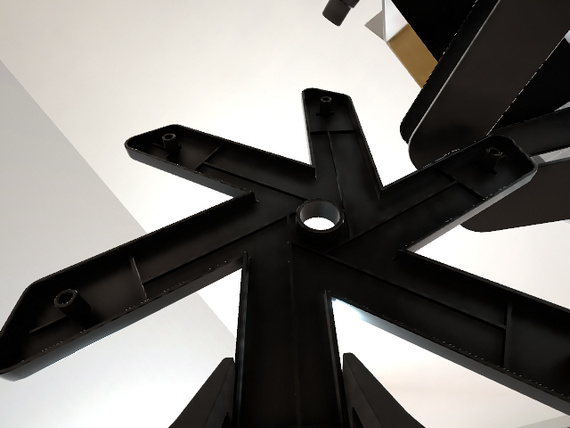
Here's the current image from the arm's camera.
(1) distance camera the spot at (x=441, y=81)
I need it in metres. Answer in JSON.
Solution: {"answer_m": 0.413}
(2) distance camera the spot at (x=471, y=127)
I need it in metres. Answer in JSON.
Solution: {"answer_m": 0.240}
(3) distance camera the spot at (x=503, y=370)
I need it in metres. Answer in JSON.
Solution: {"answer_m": 0.102}
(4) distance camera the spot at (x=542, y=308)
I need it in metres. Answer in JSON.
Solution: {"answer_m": 0.120}
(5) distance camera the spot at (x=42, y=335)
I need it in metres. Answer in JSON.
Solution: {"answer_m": 0.121}
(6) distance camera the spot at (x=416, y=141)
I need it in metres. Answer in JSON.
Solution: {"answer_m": 0.256}
